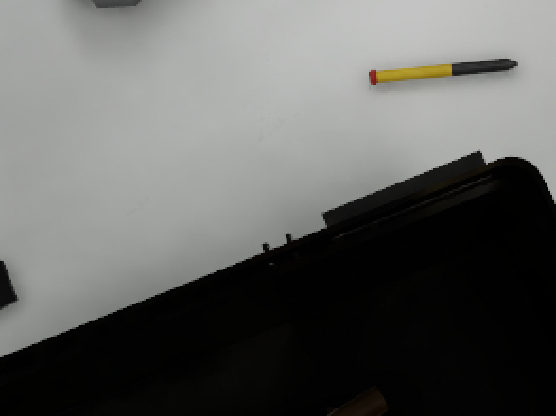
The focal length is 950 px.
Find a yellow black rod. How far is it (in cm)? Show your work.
Pixel: (456, 67)
Edges: (368, 77), (518, 63)
Size in the image = √((518 − 368)² + (77 − 63)²) = 151 px
True size ≈ 8.2 cm
Distance = focal length × true size ÷ size in the image = 950 × 8.2 ÷ 151 = 51.6 cm
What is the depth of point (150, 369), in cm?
48.0
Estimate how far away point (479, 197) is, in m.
0.387
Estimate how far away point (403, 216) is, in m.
0.385
